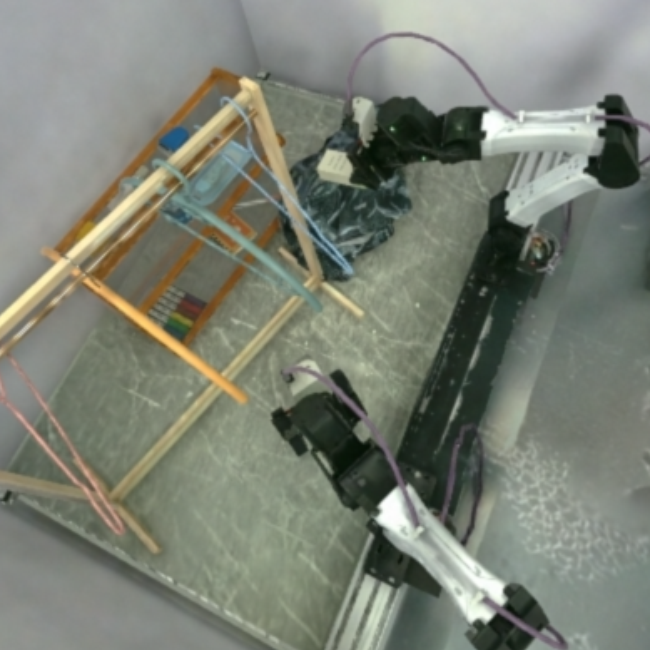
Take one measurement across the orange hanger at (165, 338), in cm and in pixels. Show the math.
Actual span: about 36.2 cm
Edges: (43, 247), (248, 400)
Apparent span = sqrt((248 - 43)^2 + (400 - 247)^2) = 256 px
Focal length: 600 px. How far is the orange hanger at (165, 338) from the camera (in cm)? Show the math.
Depth = focal length * actual span / apparent span = 600 * 36.2 / 256 = 84.8 cm
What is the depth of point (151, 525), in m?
1.14
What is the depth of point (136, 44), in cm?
115.7
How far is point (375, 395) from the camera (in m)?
1.19
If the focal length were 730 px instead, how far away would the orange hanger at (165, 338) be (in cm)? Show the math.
Depth = focal length * actual span / apparent span = 730 * 36.2 / 256 = 103.2 cm
